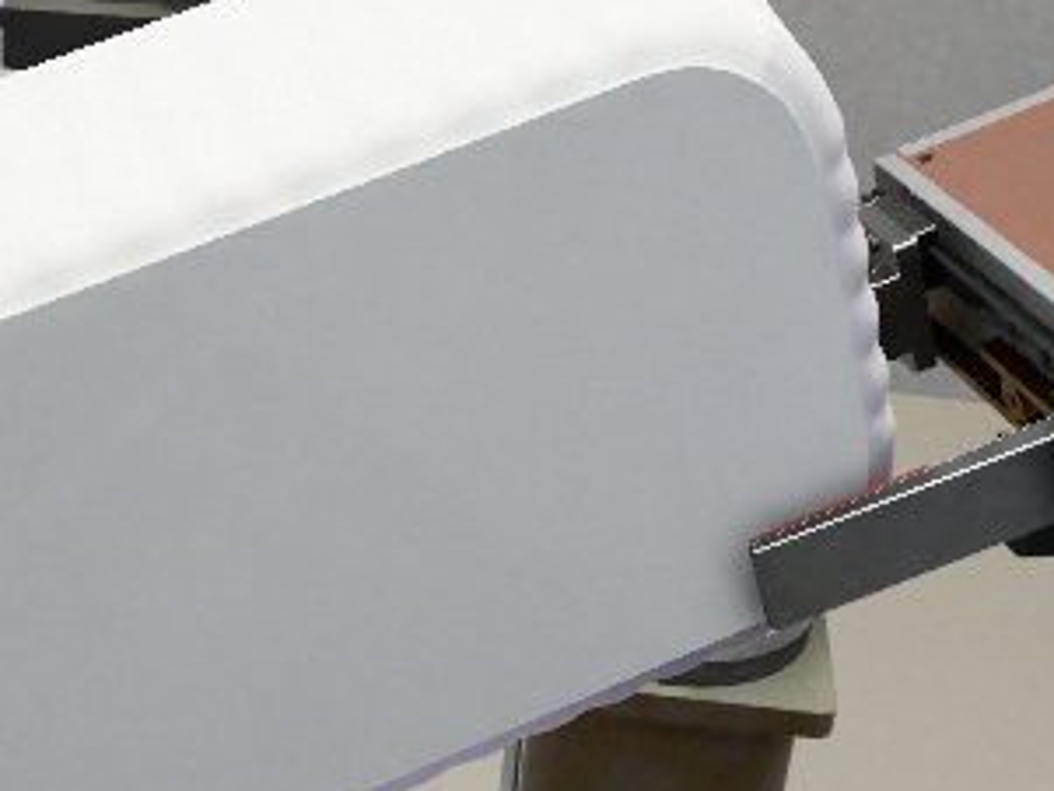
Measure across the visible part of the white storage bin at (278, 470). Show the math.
Actual span ≈ 16.5 cm
Edge pixels: (148, 24), (431, 780)
Span in pixels = √((431 - 148)² + (780 - 24)²) = 807 px
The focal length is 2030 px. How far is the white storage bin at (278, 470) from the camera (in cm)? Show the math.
Depth = focal length × actual span / span in pixels = 2030 × 16.5 / 807 = 41.5 cm
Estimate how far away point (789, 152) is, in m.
0.385
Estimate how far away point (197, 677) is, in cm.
39.9
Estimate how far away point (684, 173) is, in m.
0.379
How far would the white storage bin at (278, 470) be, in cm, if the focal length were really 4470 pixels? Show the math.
Depth = focal length × actual span / span in pixels = 4470 × 16.5 / 807 = 91.4 cm
